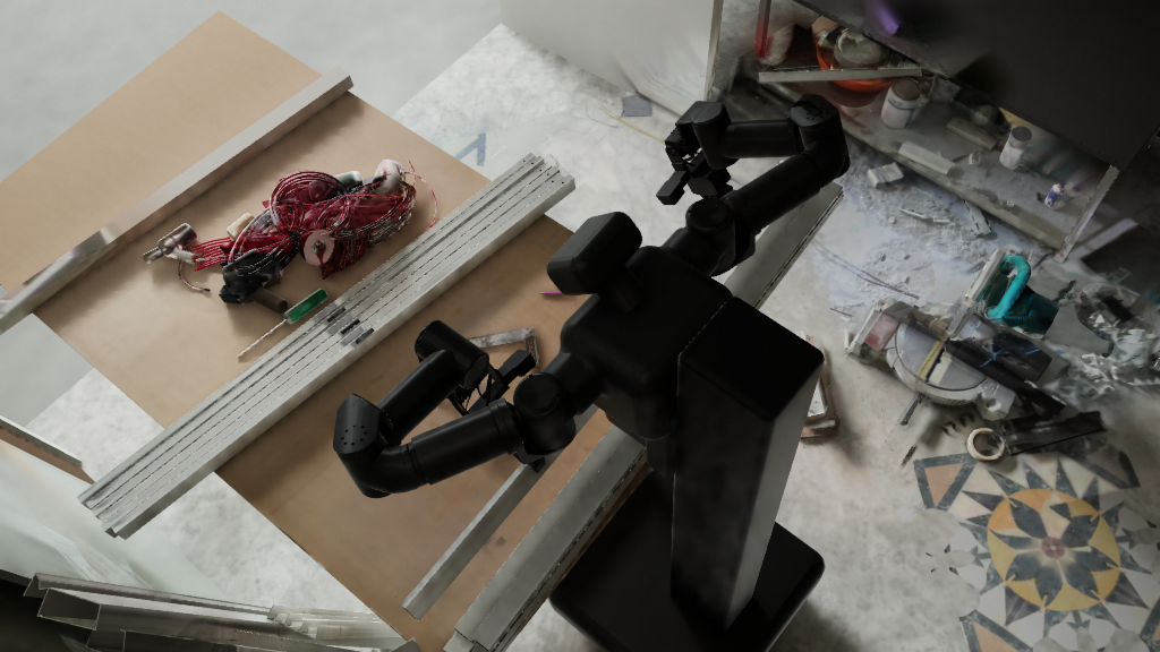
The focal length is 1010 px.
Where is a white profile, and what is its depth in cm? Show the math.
Position in the image: (526, 478)
Edges: (409, 613), (532, 467)
Span in the image = √((532 − 409)² + (613 − 467)²) = 191 px
Physical span ≈ 36.0 cm
Depth = focal length × physical span / span in the image = 1010 × 36.0 / 191 = 190.4 cm
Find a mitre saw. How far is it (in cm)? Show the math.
Position in the image: (928, 339)
Edges: (847, 349), (1046, 332)
Span in the image = √((1046 − 847)² + (349 − 332)²) = 200 px
Physical span ≈ 62.3 cm
Depth = focal length × physical span / span in the image = 1010 × 62.3 / 200 = 314.6 cm
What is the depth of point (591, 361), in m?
1.662
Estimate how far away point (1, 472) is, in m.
2.363
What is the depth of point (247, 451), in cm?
223.1
